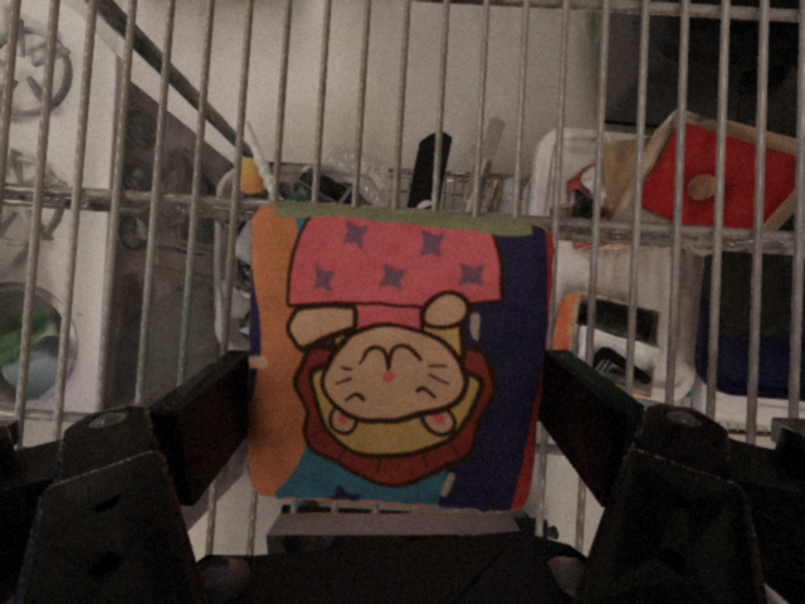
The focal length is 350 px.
Is the gripper lined up with point <582, 522> to within 5cm? Write 1 for yes and 0 for no.
0

What's the along-axis gap between the gripper tips and point <582, 522>?
approx. 3.0cm

Is the gripper going to be short of point <775, 164> even after moving 30cm in the direction it points? Write 1 for yes and 0 for no.
0

Say the move that gets the fingers lined up with point <775, 164>.
33.8cm right, then 10.3cm up

